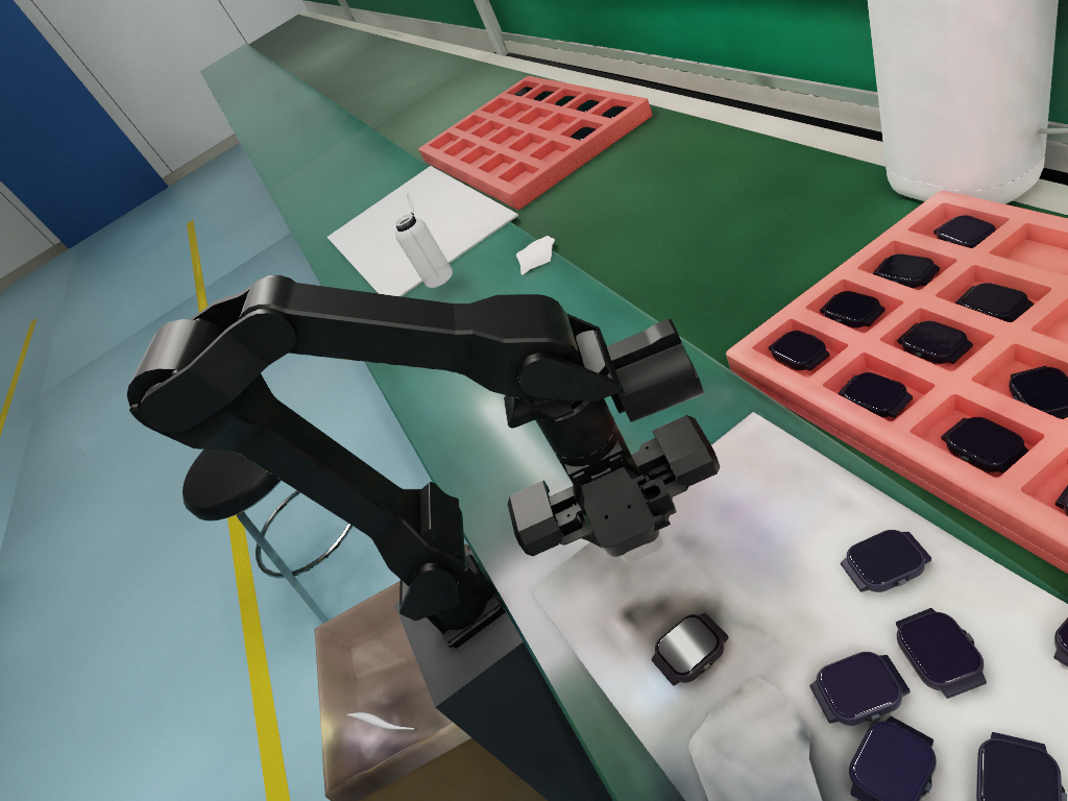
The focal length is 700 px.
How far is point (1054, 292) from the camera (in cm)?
67.2
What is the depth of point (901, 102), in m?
0.808
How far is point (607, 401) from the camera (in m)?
0.853
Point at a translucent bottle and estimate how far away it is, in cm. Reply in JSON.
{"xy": [430, 264], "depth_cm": 119.6}
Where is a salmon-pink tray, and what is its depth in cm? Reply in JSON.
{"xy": [515, 169], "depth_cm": 140.8}
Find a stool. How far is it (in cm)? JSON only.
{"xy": [218, 486], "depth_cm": 160.1}
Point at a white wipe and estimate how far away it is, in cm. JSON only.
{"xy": [755, 733], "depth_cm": 52.5}
